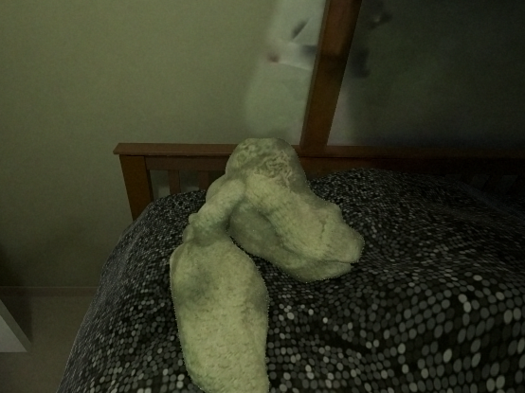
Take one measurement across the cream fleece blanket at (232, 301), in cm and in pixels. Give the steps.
True size ≈ 48.4 cm
Opposite edges: (187, 371), (308, 185)
Size in the image = √((308 - 187)² + (371 - 185)²) = 222 px
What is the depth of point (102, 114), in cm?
97.9
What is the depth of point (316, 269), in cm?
63.0
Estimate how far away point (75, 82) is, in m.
0.919
